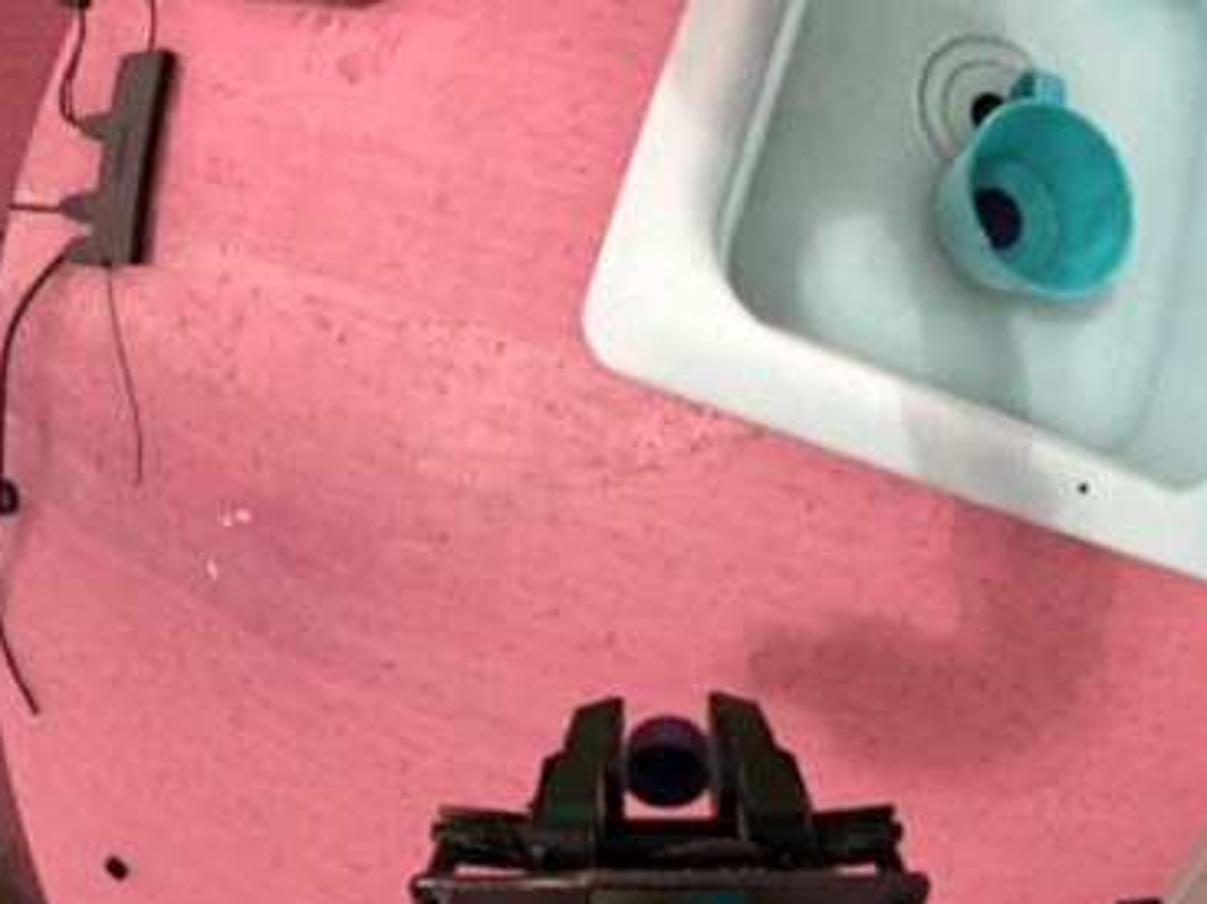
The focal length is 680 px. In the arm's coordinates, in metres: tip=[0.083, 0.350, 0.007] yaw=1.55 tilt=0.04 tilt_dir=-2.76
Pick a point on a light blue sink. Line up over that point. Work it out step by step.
Light blue sink: at (810, 287)
Where the gripper would land: (670, 608)
Gap right in the image ≈ 0.048 m
Gap up in the image ≈ 0.120 m
Image right, in the arm's axes = (cos(yaw), sin(yaw)) = (cos(1.55), sin(1.55)) = (0.021, 1.000)
Image up, in the arm's axes = (-sin(yaw), cos(yaw)) = (-1.000, 0.021)
Move = gap right * image right + gap up * image up = 0.048 * (0.021, 1.000) + 0.120 * (-1.000, 0.021) = (-0.119, 0.051) m
New position = tip + move = (0.083, 0.350) + (-0.119, 0.051) = (-0.036, 0.401) m
Distance to move = sqrt((-0.119)^2 + 0.051^2) = 0.129 m
Lined up already (within 0.02 m)? 0.129 >= 0.02, so no
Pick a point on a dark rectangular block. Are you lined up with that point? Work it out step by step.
Dark rectangular block: at (133, 175)
Where the gripper would land: (670, 608)
Gap right in the image ≈ -0.244 m
Gap up in the image ≈ 0.186 m
Image right, in the arm's axes = (cos(yaw), sin(yaw)) = (cos(1.55), sin(1.55)) = (0.021, 1.000)
Image up, in the arm's axes = (-sin(yaw), cos(yaw)) = (-1.000, 0.021)
Move = gap right * image right + gap up * image up = -0.244 * (0.021, 1.000) + 0.186 * (-1.000, 0.021) = (-0.191, -0.240) m
New position = tip + move = (0.083, 0.350) + (-0.191, -0.240) = (-0.108, 0.110) m
Distance to move = sqrt((-0.191)^2 + (-0.240)^2) = 0.307 m
Lined up (within 0.02 m)? 0.307 >= 0.02, so no
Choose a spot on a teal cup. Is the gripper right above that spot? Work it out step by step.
Teal cup: at (1067, 149)
Where the gripper would land: (670, 608)
Gap right in the image ≈ 0.132 m
Gap up in the image ≈ 0.169 m
Image right, in the arm's axes = (cos(yaw), sin(yaw)) = (cos(1.55), sin(1.55)) = (0.021, 1.000)
Image up, in the arm's axes = (-sin(yaw), cos(yaw)) = (-1.000, 0.021)
Move = gap right * image right + gap up * image up = 0.132 * (0.021, 1.000) + 0.169 * (-1.000, 0.021) = (-0.166, 0.136) m
New position = tip + move = (0.083, 0.350) + (-0.166, 0.136) = (-0.083, 0.486) m
Distance to move = sqrt((-0.166)^2 + 0.136^2) = 0.215 m
Lined up (within 0.02 m)? 0.215 >= 0.02, so no
